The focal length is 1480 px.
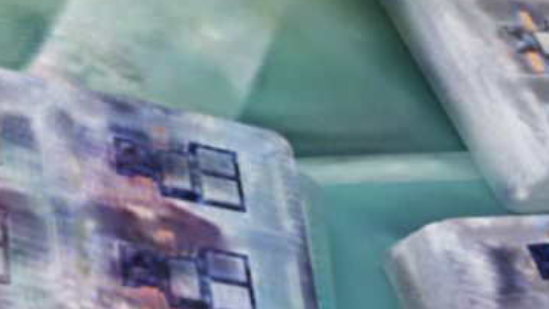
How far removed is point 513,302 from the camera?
3.459 feet

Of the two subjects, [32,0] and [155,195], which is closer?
[155,195]

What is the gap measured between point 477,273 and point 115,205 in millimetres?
287

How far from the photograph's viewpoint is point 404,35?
126.5cm

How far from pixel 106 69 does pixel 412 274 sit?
0.265 meters

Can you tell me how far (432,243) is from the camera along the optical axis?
105.7cm

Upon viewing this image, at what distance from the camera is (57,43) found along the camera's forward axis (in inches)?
41.34

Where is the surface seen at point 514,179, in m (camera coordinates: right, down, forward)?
(0.191, 0.020, 1.192)

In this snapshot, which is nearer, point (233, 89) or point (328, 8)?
point (233, 89)

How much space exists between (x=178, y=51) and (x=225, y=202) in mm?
179

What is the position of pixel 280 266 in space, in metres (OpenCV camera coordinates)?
(0.004, 0.074, 0.970)

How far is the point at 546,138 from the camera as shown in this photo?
1.211m

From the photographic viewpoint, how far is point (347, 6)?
1.257m

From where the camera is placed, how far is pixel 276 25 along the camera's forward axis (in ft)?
3.911

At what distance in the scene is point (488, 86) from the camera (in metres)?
1.210

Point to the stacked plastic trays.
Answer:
[419,266]

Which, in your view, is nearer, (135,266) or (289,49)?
(135,266)

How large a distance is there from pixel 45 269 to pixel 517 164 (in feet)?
1.528
